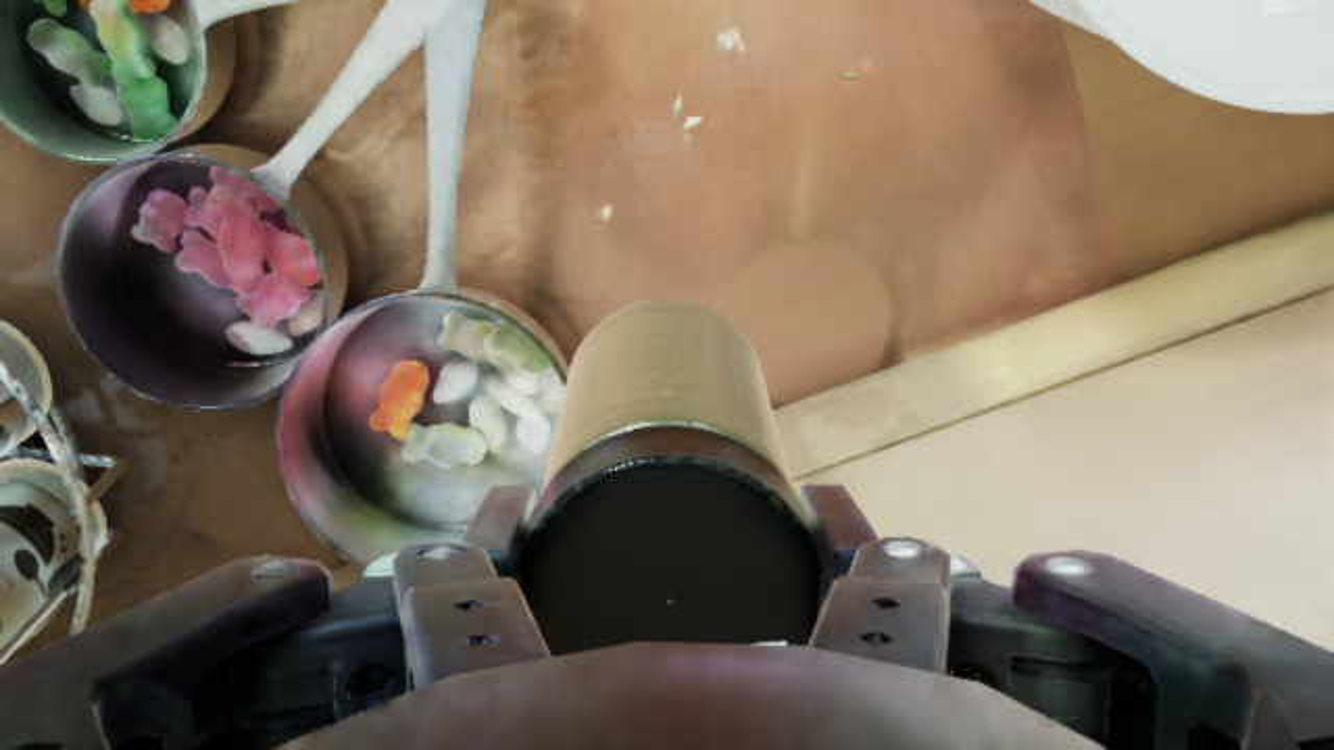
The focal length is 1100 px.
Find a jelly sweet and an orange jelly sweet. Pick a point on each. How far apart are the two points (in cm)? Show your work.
Jelly sweet: pixel (438, 438), depth ~ 33.7 cm
Orange jelly sweet: pixel (401, 401), depth ~ 33.2 cm
Gap across the image ~ 1.6 cm
Depth gap = 33.7 - 33.2 = 0.5 cm
Total distance = sqrt(gap across the image**2 + depth gap**2) = sqrt(1.6**2 + 0.5**2) = 1.7 cm
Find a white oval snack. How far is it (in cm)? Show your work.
Position in the image: (497, 434)
Opposite edges: (473, 400), (506, 441)
Size in the image = sqrt((506 - 473)**2 + (441 - 400)**2) = 53 px
Physical size ~ 1.7 cm
Depth = focal length * physical size / size in the image = 1100 * 1.7 / 53 = 35.3 cm
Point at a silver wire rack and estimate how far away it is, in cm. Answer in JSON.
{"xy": [34, 411], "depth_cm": 29.9}
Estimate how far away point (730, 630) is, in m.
0.160
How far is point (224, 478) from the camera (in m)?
0.357
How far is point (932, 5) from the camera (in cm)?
31.2
